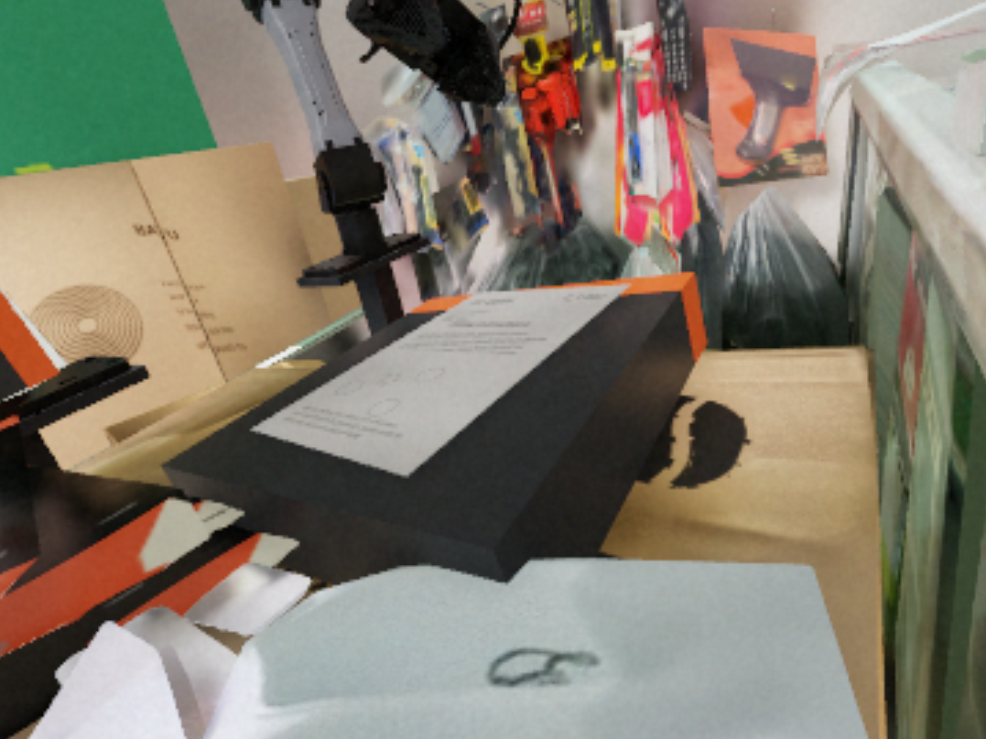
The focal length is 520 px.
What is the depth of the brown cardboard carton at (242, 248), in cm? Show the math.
Actual span ≈ 49.3 cm
Edge pixels: (199, 151), (286, 348)
Span in pixels = √((286 − 199)² + (348 − 151)²) = 215 px
Distance from the camera = focal length × actual span / span in pixels = 520 × 49.3 / 215 = 119.2 cm
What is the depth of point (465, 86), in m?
0.445
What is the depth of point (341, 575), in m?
0.173
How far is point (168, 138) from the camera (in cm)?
109.1
